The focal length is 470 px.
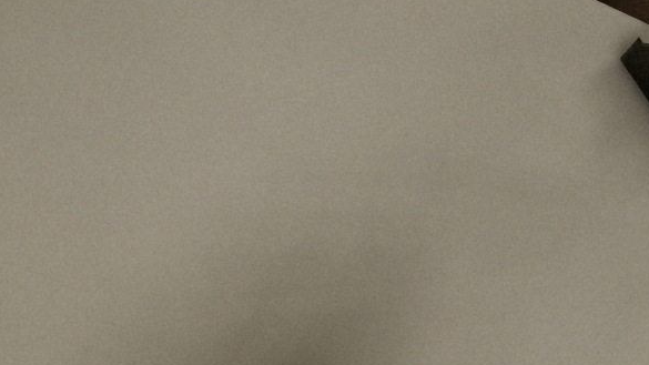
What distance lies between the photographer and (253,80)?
31.1 cm

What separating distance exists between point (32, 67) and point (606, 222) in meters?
0.368

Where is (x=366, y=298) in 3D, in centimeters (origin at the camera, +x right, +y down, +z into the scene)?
(2.2, 6.2, 24.9)

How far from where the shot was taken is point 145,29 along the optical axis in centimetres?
32.8

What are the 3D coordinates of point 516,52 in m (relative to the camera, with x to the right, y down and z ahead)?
(0.133, -0.090, 0.326)

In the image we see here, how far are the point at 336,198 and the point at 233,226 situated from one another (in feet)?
0.199

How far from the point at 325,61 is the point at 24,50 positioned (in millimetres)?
198

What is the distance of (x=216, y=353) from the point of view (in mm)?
235

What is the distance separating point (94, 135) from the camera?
0.290 m

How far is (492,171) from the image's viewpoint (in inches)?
11.19

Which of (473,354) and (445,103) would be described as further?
(445,103)

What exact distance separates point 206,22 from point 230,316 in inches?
8.01

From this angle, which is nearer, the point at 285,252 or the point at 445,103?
the point at 285,252

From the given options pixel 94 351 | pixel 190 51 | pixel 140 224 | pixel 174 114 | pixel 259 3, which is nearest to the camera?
pixel 94 351

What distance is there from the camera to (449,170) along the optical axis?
284 millimetres

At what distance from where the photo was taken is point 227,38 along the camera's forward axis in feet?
1.070

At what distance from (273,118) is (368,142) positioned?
0.062 meters

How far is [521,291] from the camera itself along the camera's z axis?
0.826 feet

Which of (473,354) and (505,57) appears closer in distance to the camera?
(473,354)

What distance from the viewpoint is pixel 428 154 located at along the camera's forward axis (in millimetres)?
288

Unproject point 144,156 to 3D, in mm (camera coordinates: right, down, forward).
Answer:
(-107, -15, 284)

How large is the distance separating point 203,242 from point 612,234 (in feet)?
0.761

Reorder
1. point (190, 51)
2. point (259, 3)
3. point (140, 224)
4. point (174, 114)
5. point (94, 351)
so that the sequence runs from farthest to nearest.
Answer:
point (259, 3)
point (190, 51)
point (174, 114)
point (140, 224)
point (94, 351)
